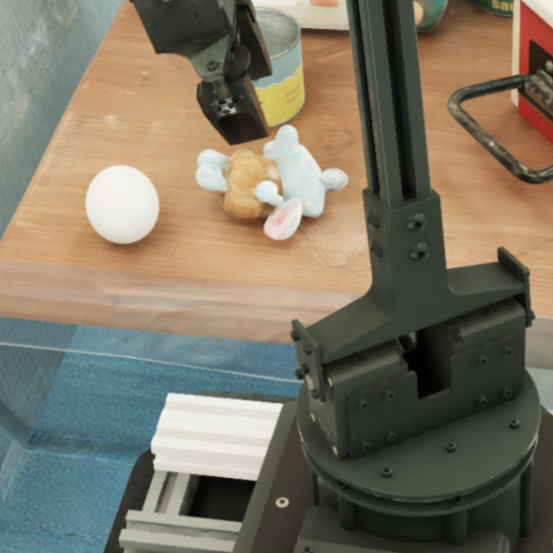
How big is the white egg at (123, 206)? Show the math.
Real span ≈ 4.6 cm
Endpoints: (94, 177), (149, 232)
Apparent span = sqrt((149 - 94)^2 + (232 - 177)^2) = 78 px
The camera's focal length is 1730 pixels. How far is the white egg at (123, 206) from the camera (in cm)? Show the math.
Distance = focal length * real span / apparent span = 1730 * 4.6 / 78 = 102.0 cm
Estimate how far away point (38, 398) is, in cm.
118.4
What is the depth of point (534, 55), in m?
1.045
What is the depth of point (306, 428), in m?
0.748
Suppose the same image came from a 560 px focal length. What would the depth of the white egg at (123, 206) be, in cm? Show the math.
Distance = focal length * real span / apparent span = 560 * 4.6 / 78 = 33.0 cm
